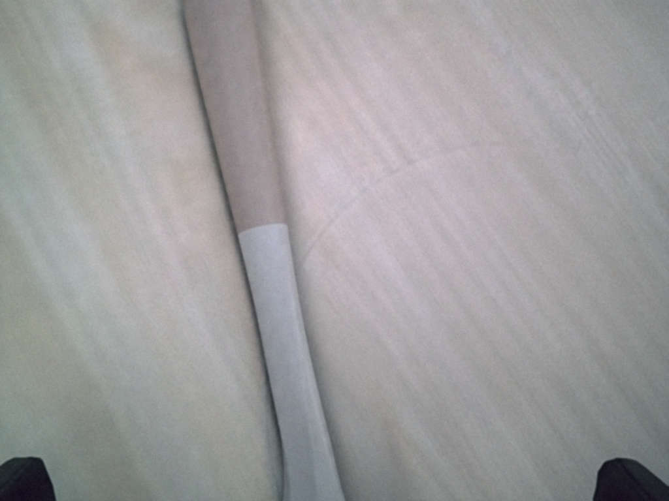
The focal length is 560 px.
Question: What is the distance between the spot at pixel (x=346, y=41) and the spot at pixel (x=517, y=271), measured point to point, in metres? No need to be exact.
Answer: 0.10 metres

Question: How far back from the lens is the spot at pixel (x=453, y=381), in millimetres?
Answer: 177 millimetres

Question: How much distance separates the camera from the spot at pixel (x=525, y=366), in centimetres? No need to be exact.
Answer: 18 centimetres

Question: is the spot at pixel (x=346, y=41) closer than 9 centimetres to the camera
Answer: no

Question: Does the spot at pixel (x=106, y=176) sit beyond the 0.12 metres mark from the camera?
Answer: yes

